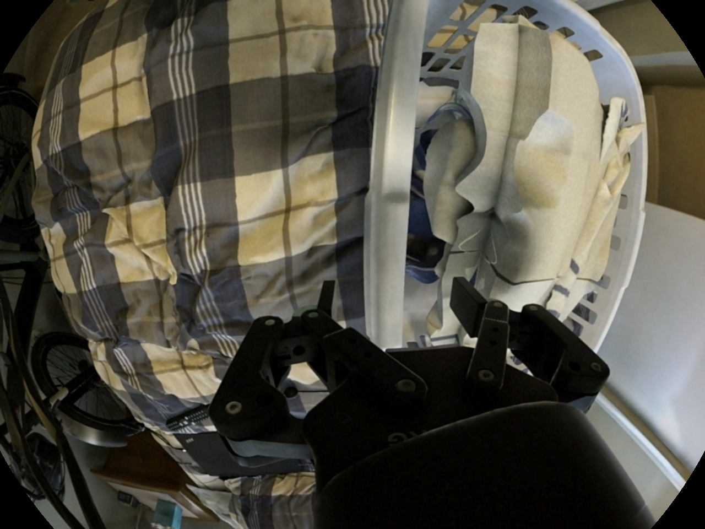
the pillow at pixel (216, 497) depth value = 66.9 centimeters.
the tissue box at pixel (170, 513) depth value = 71.6 centimeters.
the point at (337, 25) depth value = 29.8 centimeters.
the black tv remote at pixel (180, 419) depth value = 49.7 centimeters.
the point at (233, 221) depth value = 39.0 centimeters.
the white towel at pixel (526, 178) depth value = 17.5 centimeters.
